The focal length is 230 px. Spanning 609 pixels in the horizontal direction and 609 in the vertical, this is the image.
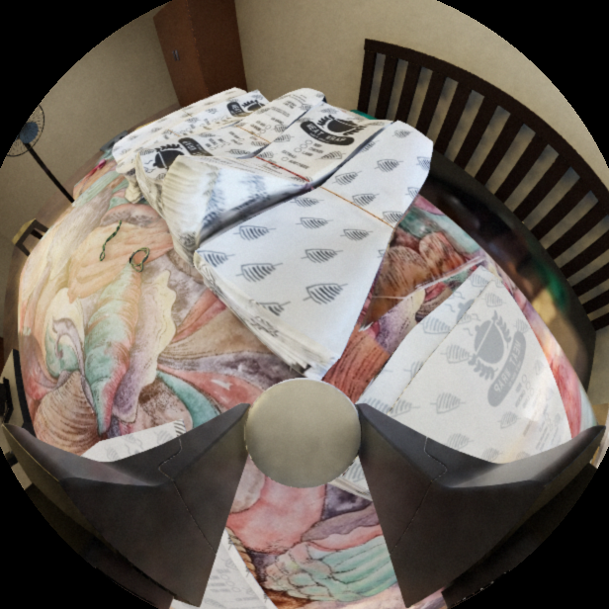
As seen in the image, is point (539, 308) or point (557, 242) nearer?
point (539, 308)

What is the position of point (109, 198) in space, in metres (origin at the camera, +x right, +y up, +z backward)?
(-0.306, 0.168, -0.243)

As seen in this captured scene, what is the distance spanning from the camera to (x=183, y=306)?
0.574 ft

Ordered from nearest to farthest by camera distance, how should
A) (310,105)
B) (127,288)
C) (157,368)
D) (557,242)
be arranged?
(157,368)
(127,288)
(310,105)
(557,242)

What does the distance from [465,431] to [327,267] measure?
0.160 metres

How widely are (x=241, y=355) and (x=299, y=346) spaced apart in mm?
51

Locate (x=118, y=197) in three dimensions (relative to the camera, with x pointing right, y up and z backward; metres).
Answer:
(-0.280, 0.162, -0.240)

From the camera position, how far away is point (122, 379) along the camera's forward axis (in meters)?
0.151

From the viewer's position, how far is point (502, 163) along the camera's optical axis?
0.692 m

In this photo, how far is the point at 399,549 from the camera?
31mm

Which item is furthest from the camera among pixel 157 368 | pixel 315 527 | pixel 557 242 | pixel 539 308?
pixel 557 242

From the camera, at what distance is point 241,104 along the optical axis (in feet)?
0.904

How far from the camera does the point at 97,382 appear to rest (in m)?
0.148

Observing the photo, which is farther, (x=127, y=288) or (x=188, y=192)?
(x=127, y=288)

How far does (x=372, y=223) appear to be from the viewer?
18.8cm

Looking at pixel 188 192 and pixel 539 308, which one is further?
pixel 539 308

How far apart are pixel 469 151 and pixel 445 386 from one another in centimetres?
126.5

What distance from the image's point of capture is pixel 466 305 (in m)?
0.161

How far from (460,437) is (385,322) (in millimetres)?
109

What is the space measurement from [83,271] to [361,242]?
0.324 metres

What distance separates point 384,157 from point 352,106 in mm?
1540

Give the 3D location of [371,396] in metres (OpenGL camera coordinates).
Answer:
(0.044, -0.060, -0.138)

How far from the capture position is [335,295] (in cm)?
14.5
